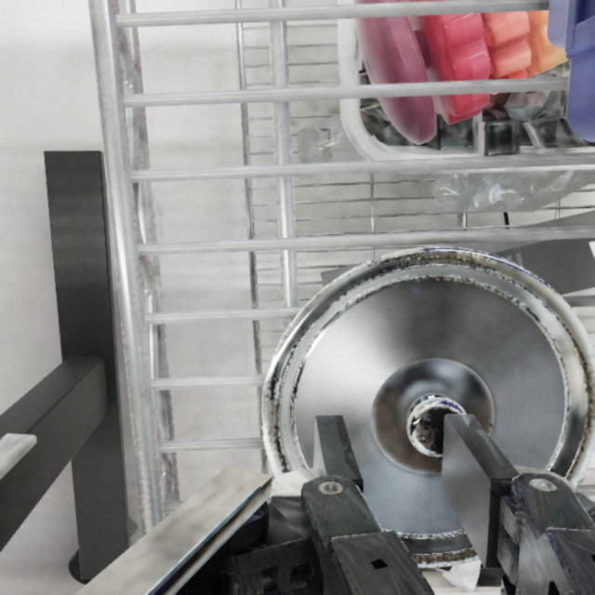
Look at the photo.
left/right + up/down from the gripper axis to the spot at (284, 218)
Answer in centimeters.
The alignment correction needed for the spot at (284, 218) in the end effector's frame is 2.9 cm left and 6.1 cm up.
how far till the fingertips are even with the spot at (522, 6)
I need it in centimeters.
Roughly 1.5 cm ahead of the tips.
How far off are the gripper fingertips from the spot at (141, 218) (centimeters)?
roughly 10.1 cm
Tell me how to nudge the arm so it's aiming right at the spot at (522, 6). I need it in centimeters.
3.3 cm right and 11.7 cm up, then it's aligned.
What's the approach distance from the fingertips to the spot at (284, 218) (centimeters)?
The spot at (284, 218): 1.9 cm.
